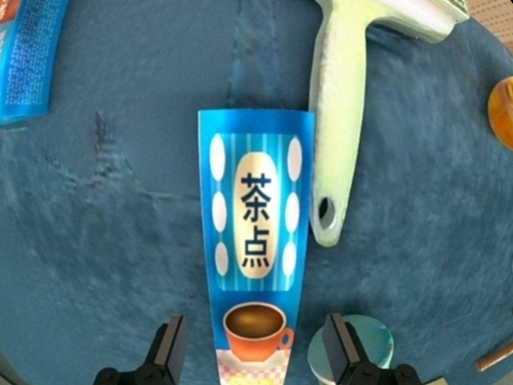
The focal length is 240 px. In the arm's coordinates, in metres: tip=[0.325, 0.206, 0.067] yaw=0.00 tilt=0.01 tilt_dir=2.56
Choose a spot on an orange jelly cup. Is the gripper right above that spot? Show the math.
Orange jelly cup: at (498, 127)
Spot straight below the gripper: (256, 319)
Error right in the image ≈ 0.208 m
Error up in the image ≈ 0.139 m
Image right, in the arm's axes = (cos(yaw), sin(yaw)) = (cos(0.00), sin(0.00)) = (1.000, 0.000)
Image up, in the arm's axes = (-sin(yaw), cos(yaw)) = (0.000, 1.000)
Move = error right · image right + error up · image up = 0.208 · (1.000, 0.000) + 0.139 · (0.000, 1.000) = (0.208, 0.139) m
Target = tip + move = (0.325, 0.206) + (0.208, 0.139) = (0.533, 0.345) m
Length of the move = √(0.208² + 0.139²) = 0.250 m
Lined up (within 0.02 m)? 0.250 ≥ 0.02, so no
